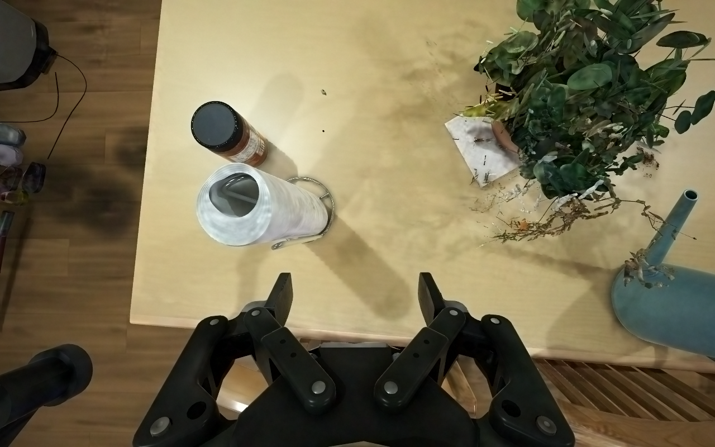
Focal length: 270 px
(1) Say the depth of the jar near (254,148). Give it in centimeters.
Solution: That's 46.9 cm.
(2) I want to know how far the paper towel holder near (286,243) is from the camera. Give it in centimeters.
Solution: Around 29.1 cm.
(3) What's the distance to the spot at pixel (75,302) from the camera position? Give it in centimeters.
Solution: Roughly 128.4 cm from the viewpoint.
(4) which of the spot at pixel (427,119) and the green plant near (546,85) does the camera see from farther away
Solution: Probably the spot at pixel (427,119).
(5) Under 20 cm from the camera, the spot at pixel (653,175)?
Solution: no
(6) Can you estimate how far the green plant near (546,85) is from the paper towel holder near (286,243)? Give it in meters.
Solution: 0.346 m
